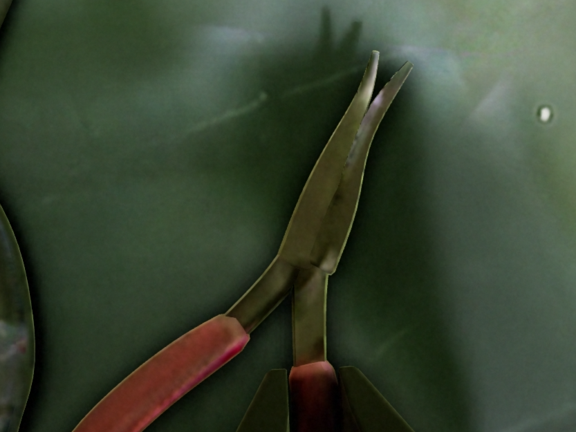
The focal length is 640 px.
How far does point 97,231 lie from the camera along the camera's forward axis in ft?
0.453

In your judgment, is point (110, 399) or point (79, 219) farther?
point (79, 219)

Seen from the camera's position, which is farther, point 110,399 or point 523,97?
point 523,97

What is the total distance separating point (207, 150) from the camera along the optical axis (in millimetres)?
140

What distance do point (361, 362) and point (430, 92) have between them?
0.197 feet

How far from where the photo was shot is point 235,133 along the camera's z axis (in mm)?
141

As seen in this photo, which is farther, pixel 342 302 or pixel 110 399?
pixel 342 302

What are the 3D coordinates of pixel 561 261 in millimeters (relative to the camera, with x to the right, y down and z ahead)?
(57, 10, 134)

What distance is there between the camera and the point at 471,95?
14.0 cm

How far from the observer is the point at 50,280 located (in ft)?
0.448

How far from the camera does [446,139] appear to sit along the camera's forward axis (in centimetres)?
13.9

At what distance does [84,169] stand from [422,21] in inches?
3.22

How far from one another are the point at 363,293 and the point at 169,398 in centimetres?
4.6

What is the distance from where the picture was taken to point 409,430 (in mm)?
81

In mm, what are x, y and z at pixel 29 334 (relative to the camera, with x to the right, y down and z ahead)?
(-52, 24, 129)

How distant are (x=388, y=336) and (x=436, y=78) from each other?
0.057 metres

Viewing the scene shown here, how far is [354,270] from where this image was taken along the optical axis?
0.443 feet
